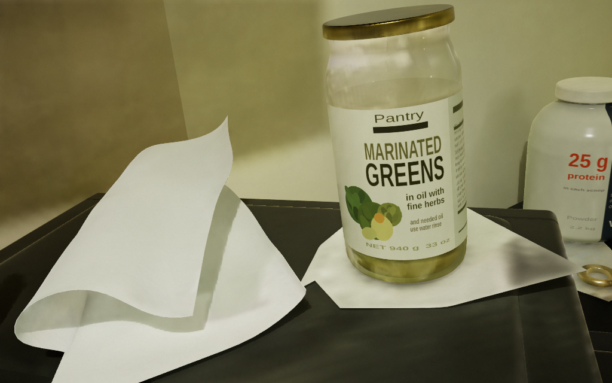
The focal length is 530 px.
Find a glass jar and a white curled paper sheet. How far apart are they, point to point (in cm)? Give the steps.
Glass jar: at (410, 101), depth ~ 32.3 cm
White curled paper sheet: at (114, 313), depth ~ 37.0 cm
Offset in the image plane ~ 24.1 cm
Depth offset = 37.0 - 32.3 = 4.7 cm
Straight-line distance = sqrt(offset in the image plane**2 + depth offset**2) = sqrt(24.1**2 + 4.7**2) = 24.6 cm
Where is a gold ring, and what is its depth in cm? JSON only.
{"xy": [590, 269], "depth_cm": 92.8}
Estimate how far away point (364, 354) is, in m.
0.317
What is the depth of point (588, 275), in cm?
90.7
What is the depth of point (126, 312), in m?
0.372
